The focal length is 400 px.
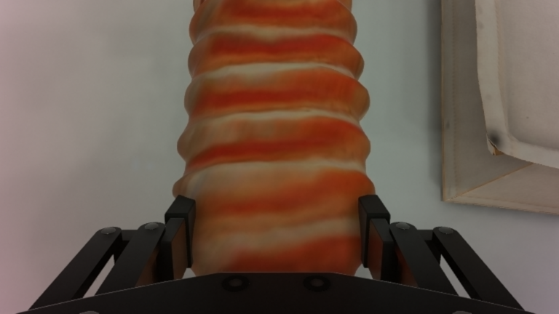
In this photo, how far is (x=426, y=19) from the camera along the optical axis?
0.861 feet

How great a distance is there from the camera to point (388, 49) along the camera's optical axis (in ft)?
0.834

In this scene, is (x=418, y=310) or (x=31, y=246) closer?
(x=418, y=310)

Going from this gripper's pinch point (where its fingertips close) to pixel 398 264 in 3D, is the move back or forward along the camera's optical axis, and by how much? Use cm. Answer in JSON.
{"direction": "back", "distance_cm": 3.0}

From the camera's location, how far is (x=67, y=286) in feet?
0.252

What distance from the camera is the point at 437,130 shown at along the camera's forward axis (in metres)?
0.234

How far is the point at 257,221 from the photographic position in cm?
11.5

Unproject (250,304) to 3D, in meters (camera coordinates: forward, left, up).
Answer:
(0.067, 0.005, -0.025)

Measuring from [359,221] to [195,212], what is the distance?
5.1 cm

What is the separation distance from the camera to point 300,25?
141 mm

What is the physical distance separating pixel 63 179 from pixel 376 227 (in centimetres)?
19.0

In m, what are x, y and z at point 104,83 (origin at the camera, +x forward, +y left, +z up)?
(0.246, 0.109, 0.045)

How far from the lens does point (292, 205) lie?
11.9 cm

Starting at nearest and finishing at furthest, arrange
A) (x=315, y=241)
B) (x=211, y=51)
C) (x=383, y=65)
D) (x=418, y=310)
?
(x=418, y=310), (x=315, y=241), (x=211, y=51), (x=383, y=65)

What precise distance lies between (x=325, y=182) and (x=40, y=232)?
0.572ft

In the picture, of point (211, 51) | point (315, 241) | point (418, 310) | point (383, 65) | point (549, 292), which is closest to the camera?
point (418, 310)

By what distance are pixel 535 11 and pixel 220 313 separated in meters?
0.204

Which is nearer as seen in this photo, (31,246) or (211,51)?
(211,51)

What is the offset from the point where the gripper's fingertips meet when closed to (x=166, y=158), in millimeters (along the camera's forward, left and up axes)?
(99, 65, 19)

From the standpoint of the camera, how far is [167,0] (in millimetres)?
268

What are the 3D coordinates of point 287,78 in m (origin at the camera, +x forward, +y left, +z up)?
(0.131, -0.003, 0.026)

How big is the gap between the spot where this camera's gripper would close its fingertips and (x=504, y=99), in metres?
0.116

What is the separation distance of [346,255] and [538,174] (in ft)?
0.447

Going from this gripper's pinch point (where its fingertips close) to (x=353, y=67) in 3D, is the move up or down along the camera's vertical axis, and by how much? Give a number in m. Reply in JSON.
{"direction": "up", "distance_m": 0.054}

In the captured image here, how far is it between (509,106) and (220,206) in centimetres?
13.4

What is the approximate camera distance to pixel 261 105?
129 millimetres

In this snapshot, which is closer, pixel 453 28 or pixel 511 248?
pixel 511 248
